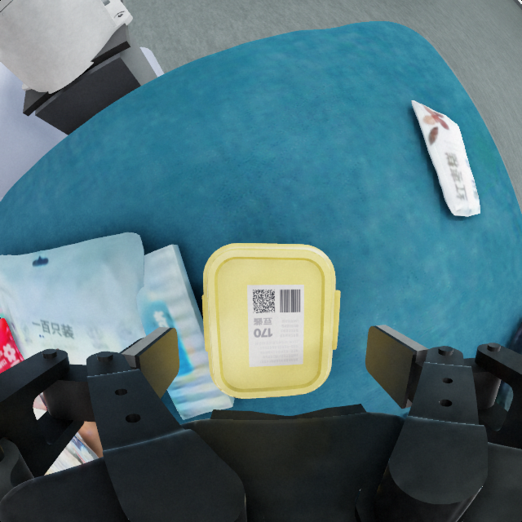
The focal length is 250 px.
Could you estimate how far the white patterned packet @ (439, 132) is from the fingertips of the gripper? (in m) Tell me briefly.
Roughly 0.234 m.
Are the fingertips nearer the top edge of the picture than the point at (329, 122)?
No.
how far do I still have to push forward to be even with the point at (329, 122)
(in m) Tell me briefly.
0.087 m forward.
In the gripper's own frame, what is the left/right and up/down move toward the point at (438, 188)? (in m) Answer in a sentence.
The gripper should go 0.163 m to the right and 0.106 m up.
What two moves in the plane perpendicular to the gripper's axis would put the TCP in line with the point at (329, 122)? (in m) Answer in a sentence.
It's 0.055 m to the right and 0.158 m up in the gripper's frame.
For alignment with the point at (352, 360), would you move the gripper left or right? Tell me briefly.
Right, I think.
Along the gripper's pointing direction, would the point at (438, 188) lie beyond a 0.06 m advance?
yes
